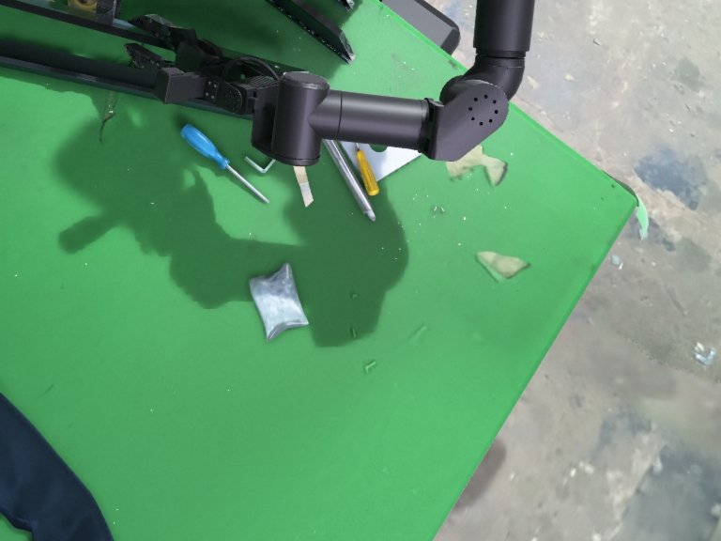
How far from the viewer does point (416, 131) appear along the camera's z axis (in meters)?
1.311

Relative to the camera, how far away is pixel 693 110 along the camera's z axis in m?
2.782

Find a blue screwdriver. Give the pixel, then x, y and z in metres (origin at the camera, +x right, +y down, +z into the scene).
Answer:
(192, 136), at (-0.280, -0.223, 1.484)

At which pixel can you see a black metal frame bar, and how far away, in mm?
(329, 35), 1586 mm

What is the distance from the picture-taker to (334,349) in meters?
1.486

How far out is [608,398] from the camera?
2.493 m

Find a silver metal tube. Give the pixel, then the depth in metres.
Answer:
(332, 144), 1.548 metres

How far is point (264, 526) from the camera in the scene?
4.578 ft

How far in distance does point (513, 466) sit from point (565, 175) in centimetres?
100.9

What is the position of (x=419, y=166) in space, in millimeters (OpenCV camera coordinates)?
(106, -187, 1598)

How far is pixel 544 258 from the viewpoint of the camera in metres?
1.613

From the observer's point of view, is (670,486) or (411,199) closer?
(411,199)

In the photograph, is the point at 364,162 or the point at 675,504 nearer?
the point at 364,162

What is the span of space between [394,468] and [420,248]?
0.381 metres

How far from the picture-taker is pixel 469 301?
61.44 inches

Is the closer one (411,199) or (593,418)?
(411,199)

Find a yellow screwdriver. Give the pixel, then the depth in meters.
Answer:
[373,184], 1.538 meters

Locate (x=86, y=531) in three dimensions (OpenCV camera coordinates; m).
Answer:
(-0.408, 0.388, 1.324)

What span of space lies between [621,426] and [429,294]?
3.882 ft

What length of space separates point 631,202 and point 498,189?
10.56 inches

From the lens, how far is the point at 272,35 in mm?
1591
